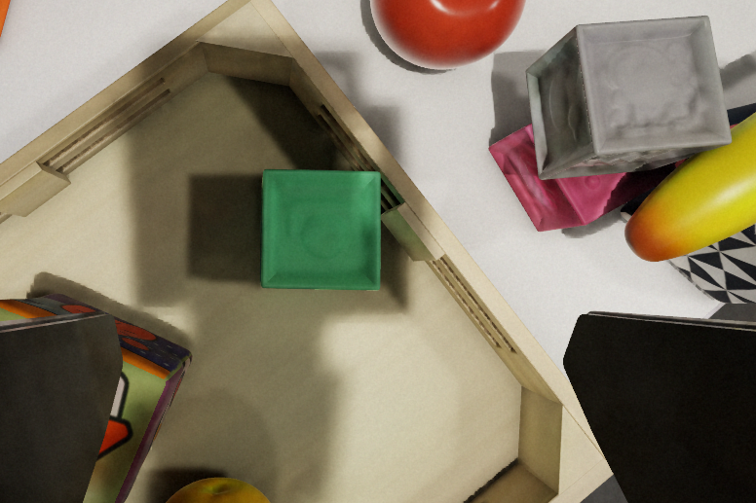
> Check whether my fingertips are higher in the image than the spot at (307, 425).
Yes.
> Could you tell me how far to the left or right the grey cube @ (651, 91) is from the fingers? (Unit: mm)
Right: 134 millimetres.
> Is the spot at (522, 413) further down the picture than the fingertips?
Yes.
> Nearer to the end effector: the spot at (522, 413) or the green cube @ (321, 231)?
The green cube @ (321, 231).
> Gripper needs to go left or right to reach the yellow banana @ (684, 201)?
Right.
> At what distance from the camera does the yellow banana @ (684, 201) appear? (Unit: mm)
Roughly 264 millimetres.
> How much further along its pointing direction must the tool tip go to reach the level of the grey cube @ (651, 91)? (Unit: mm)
Roughly 164 millimetres.
